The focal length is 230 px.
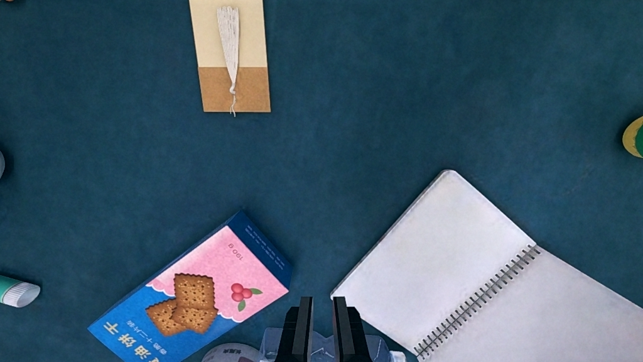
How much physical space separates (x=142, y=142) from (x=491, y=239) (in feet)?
1.35

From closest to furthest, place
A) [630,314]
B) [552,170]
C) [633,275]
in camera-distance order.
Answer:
[630,314], [552,170], [633,275]

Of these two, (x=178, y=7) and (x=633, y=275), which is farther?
(x=633, y=275)

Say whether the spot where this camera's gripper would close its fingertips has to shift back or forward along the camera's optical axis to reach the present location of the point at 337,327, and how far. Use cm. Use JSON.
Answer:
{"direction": "back", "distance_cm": 1.8}

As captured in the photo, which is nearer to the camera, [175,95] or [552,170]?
[175,95]

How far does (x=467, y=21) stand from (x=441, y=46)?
0.03 metres

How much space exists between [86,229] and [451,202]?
43.0 cm

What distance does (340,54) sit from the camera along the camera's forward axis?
0.764ft

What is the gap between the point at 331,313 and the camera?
0.31m

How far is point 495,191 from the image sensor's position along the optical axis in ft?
0.88

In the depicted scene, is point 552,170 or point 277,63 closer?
point 277,63

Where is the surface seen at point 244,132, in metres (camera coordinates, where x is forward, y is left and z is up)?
(0.252, 0.083, 0.052)

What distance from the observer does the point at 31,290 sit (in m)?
0.29

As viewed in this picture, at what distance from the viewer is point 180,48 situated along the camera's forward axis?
231 mm

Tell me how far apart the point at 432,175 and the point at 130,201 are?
0.35m

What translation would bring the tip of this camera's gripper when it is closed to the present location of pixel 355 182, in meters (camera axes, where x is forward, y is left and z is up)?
(0.135, -0.037, 0.075)

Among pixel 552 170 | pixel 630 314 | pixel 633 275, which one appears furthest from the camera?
pixel 633 275

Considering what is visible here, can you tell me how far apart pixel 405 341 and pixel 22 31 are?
1.800ft

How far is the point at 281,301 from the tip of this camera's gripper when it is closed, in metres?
0.20

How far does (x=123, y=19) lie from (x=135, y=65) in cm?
4.1

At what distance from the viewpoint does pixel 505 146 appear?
256mm

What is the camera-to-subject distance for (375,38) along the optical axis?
0.23 metres

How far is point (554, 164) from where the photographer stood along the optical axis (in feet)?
0.86

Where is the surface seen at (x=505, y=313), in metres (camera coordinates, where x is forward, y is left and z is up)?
(0.269, -0.212, -0.153)

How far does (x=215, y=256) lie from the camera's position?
23.7 centimetres

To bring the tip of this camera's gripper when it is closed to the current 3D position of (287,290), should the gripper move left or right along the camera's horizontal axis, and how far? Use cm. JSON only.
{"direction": "left", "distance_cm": 3.7}

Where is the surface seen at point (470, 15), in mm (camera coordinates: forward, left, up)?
(225, -144, 160)
